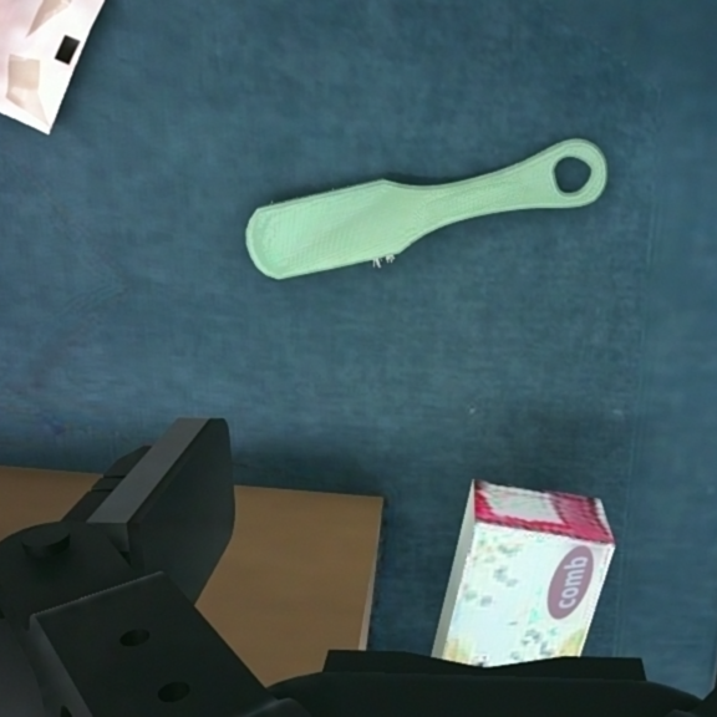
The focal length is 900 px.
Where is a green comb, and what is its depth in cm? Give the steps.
Pixel: (284, 234)
Edges: (249, 251), (607, 173)
Size in pixels = sqrt((607 - 249)**2 + (251 - 173)**2) = 366 px
Physical size ~ 16.6 cm
Distance from the camera = focal length * physical size / size in pixels = 900 * 16.6 / 366 = 40.8 cm
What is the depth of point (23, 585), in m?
0.095
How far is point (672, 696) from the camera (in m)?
0.082
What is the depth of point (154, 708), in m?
0.071
